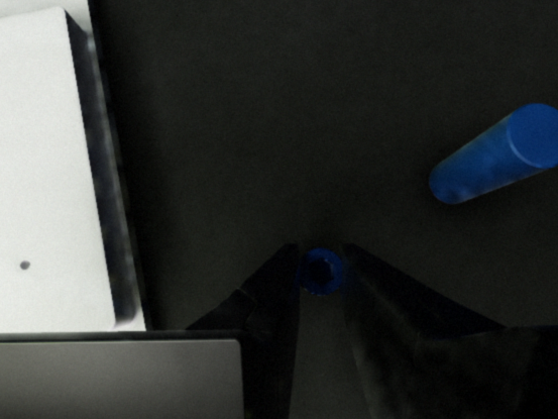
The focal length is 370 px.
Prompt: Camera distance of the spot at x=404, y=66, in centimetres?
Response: Approximately 13.9 cm.

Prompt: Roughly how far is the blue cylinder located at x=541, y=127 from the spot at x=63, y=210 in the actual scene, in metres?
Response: Estimated: 0.130 m.

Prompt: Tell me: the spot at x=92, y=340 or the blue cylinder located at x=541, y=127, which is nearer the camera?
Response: Should be the spot at x=92, y=340.

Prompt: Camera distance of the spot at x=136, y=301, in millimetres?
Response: Roughly 121 mm from the viewpoint.

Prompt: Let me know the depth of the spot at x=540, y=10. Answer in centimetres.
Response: I'd say 14.1 cm.

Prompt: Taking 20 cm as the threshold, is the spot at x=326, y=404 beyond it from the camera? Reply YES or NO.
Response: NO

